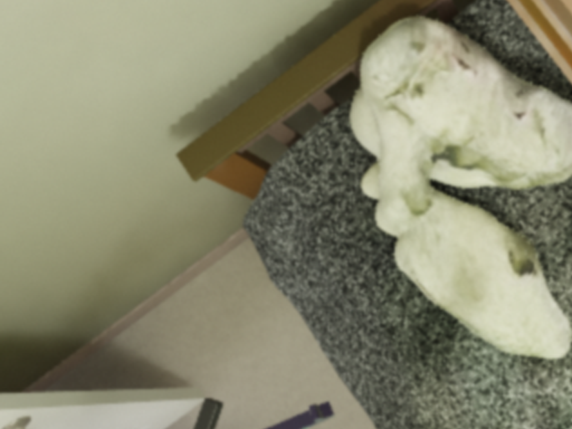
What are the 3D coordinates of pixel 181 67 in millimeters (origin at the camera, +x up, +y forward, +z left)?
(263, 1925, 183)

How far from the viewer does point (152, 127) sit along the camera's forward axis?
6.759ft

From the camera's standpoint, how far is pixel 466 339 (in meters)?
1.89

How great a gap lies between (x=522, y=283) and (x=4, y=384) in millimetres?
1552

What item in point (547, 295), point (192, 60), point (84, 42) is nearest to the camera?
point (84, 42)

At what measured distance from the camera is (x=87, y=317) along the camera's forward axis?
2.74 metres

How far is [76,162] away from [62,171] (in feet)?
0.10

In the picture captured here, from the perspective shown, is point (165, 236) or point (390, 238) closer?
point (390, 238)

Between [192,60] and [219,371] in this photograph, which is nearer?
[192,60]

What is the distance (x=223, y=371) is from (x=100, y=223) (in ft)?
2.35

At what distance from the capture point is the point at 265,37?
1995mm

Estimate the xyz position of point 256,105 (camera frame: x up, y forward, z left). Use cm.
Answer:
(19.7, 192.3, 5.1)

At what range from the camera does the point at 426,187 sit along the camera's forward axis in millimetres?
1871

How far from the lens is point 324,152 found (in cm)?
202.7

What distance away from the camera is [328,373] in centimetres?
275.6

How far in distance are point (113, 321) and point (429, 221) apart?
126.4cm

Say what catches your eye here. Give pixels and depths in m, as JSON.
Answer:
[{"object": "cream blanket", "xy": [444, 248], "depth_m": 1.851}]

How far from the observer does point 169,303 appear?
2.93 metres
